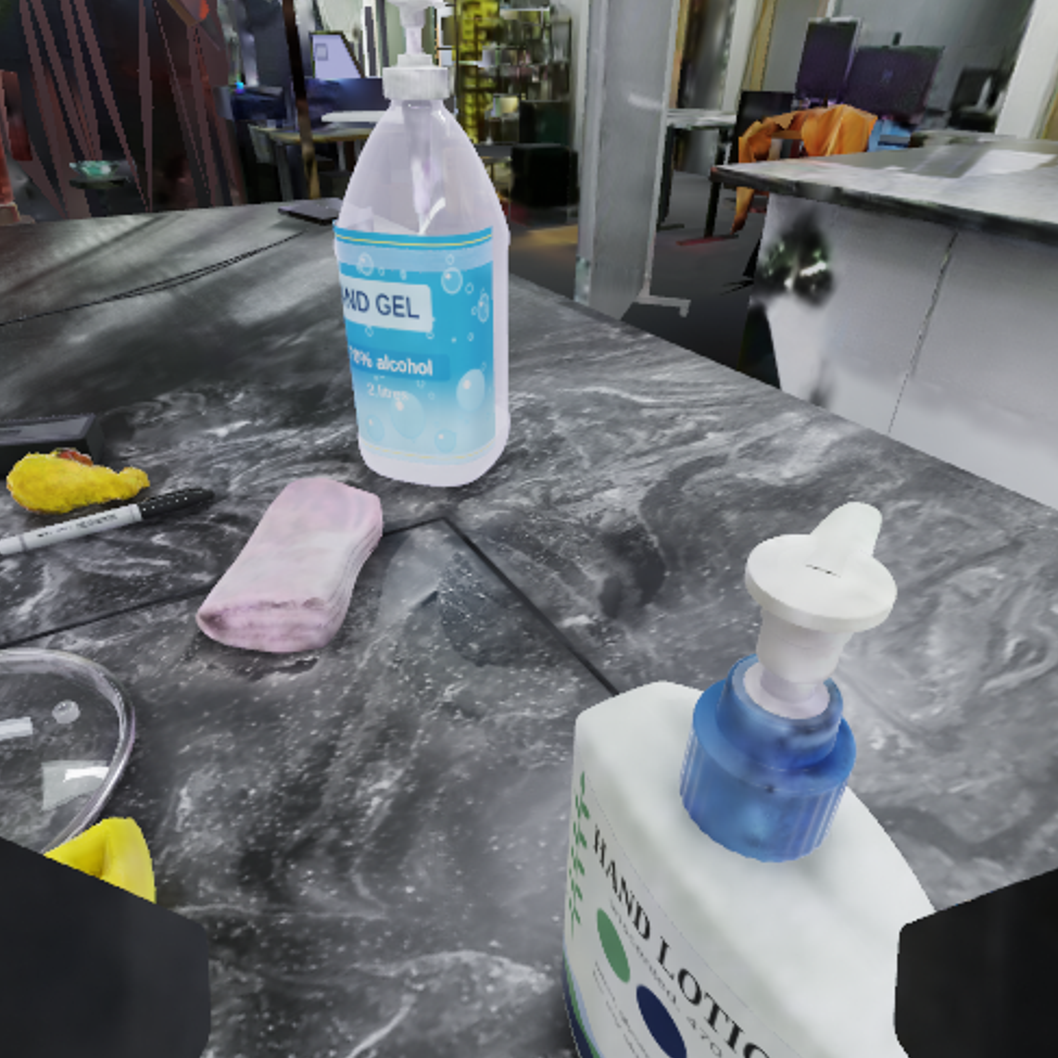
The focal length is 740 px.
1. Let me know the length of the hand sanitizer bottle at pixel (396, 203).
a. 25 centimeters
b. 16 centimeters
a
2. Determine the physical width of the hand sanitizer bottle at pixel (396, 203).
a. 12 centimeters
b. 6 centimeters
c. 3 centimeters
a
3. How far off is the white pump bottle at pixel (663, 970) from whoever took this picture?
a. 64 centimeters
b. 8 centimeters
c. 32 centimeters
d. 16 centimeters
d
